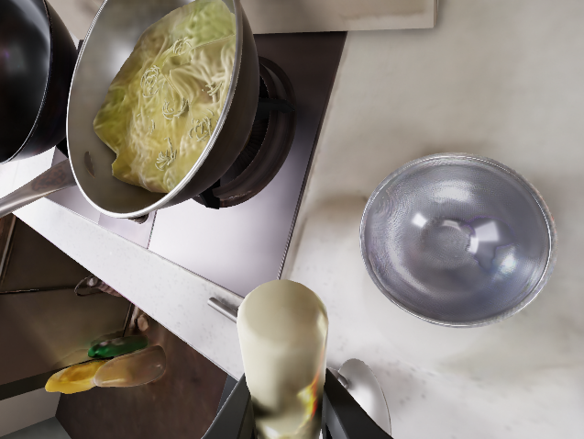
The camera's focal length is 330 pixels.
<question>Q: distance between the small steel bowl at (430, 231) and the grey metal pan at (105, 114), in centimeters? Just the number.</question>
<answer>45.6</answer>
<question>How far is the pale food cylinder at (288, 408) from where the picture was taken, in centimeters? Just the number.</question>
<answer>7.8</answer>
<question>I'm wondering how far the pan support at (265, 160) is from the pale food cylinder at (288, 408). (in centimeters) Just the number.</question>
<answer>37.6</answer>
